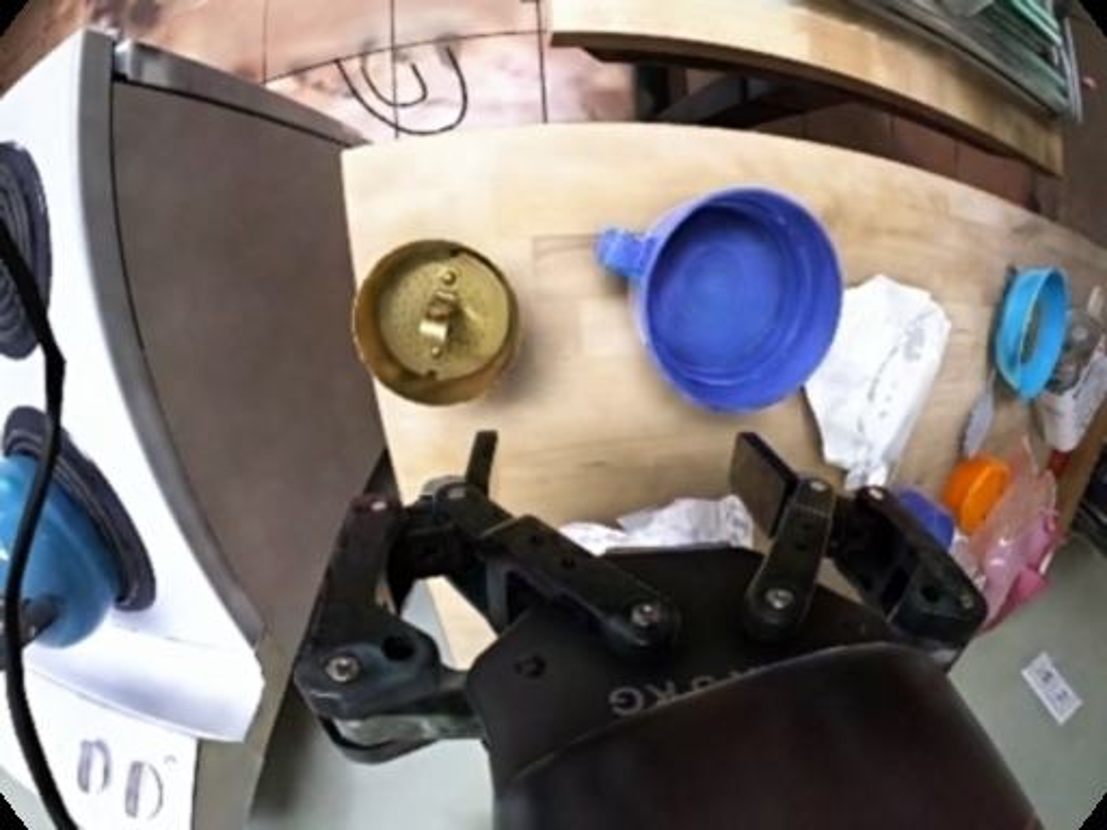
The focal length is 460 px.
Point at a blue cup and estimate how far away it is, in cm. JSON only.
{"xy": [768, 271], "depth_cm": 23.3}
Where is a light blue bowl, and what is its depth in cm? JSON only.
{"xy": [1021, 305], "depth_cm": 21.7}
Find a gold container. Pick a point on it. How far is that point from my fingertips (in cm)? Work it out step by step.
Where the fingertips would meet: pixel (615, 442), depth: about 17.1 cm
Gold container: pixel (372, 340), depth: about 18.9 cm
Forward = object depth - fingertip depth = 18.9 - 17.1 = 1.8 cm
Right of the fingertips: about -10.2 cm
Down from the fingertips: about -4.3 cm
Straight-line distance = sqrt(forward^2 + right^2 + down^2) = sqrt(1.8^2 + (-10.2)^2 + (-4.3)^2) = 11.2 cm
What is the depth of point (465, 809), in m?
0.34
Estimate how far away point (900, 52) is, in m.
0.21
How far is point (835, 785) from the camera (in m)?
0.03
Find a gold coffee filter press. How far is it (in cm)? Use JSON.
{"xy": [450, 295], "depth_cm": 18.8}
